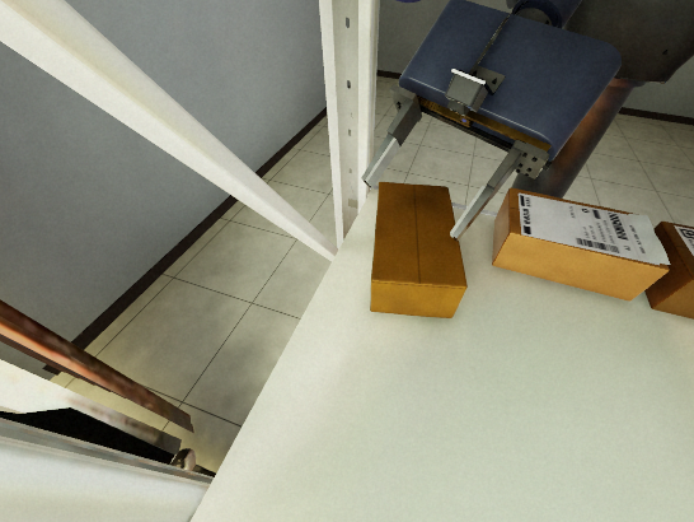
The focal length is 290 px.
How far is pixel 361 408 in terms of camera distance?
0.245 metres

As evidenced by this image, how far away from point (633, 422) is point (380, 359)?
8.28 inches

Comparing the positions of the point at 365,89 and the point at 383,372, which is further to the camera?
the point at 365,89

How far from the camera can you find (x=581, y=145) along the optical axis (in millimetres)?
609

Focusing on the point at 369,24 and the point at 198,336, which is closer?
the point at 369,24

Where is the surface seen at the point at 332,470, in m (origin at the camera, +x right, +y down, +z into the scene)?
(-0.006, 0.146, 0.221)

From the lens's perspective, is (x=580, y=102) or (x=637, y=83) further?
(x=637, y=83)

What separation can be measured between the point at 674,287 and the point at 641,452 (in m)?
0.162

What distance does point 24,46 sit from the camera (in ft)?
0.317

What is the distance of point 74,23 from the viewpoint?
0.296 ft

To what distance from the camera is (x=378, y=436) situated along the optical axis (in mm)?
232

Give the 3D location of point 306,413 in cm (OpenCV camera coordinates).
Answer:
(-2.7, 11.7, 24.6)

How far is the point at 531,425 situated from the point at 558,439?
20 millimetres

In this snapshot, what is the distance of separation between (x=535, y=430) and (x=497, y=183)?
19.7 cm

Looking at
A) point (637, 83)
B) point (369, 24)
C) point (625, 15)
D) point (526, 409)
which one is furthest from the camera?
point (637, 83)

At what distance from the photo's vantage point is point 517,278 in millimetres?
315

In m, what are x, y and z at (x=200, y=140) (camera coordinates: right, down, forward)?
(-0.067, -0.058, 0.143)

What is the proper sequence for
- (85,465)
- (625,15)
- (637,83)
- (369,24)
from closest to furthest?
(85,465), (369,24), (625,15), (637,83)

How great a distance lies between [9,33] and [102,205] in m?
1.965

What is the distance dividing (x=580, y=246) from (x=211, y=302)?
202.6 centimetres

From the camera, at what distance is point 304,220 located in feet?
0.900

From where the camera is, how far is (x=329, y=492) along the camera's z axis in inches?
8.43

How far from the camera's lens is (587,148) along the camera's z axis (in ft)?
2.013
